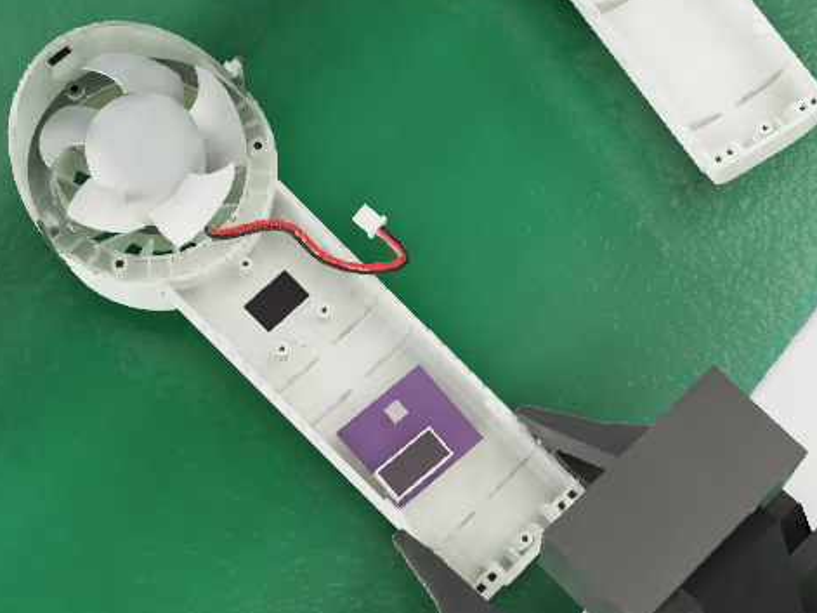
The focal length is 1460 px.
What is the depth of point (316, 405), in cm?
38.5
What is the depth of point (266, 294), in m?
0.389
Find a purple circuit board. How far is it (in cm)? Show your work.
Pixel: (415, 421)
Edges: (368, 471), (450, 400)
Size in the image = √((450 - 368)² + (471 - 400)²) = 108 px
Actual size ≈ 2.9 cm
Depth = focal length × actual size / size in the image = 1460 × 2.9 / 108 = 39.2 cm
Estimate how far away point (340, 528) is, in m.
0.401
